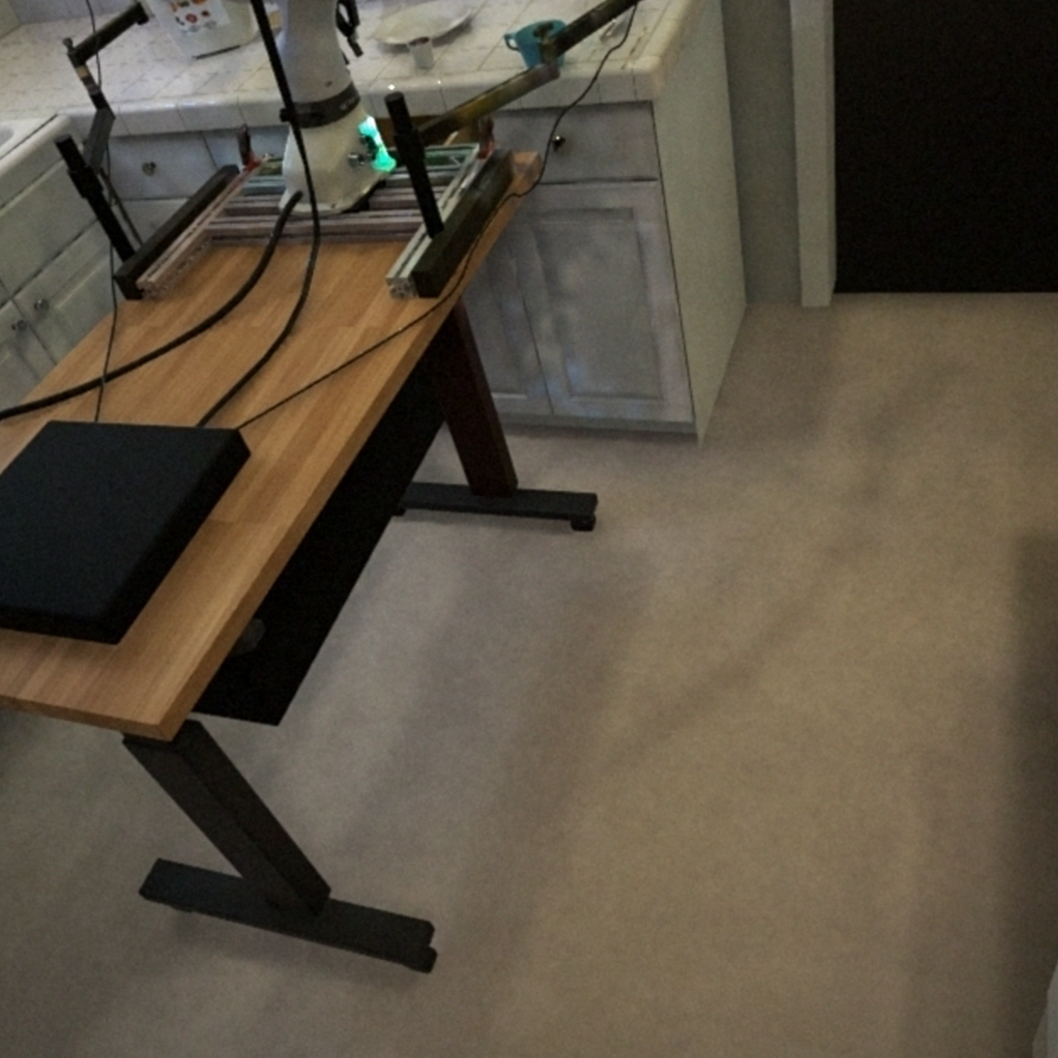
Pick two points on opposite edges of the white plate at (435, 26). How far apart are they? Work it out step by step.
Real span ≈ 21.0 cm
Opposite edges: (374, 35), (471, 10)
Span in pixels = √((471 − 374)² + (35 − 10)²) = 100 px
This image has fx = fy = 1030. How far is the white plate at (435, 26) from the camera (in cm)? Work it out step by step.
Distance = focal length × real span ÷ span in pixels = 1030 × 21.0 ÷ 100 = 216.3 cm
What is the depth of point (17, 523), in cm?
126.7
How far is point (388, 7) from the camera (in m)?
2.317
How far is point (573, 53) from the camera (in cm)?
190.7
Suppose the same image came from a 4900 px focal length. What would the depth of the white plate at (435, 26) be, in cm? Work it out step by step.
Distance = focal length × real span ÷ span in pixels = 4900 × 21.0 ÷ 100 = 1029.0 cm
